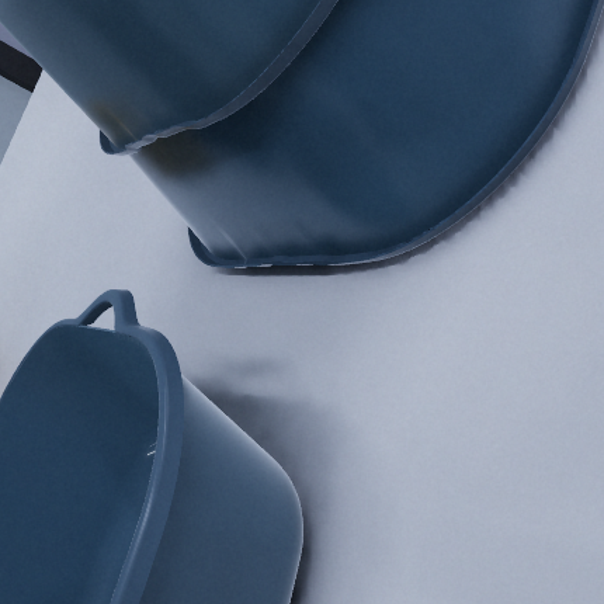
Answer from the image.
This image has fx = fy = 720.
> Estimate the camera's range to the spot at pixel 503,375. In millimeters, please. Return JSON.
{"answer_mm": 178}
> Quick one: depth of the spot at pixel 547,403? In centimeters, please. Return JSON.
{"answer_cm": 16.6}
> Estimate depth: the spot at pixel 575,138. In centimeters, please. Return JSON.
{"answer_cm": 18.9}
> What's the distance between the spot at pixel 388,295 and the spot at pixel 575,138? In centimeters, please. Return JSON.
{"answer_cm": 6.6}
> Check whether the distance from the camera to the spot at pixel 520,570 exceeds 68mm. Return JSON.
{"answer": true}
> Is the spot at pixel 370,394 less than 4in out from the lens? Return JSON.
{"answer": false}
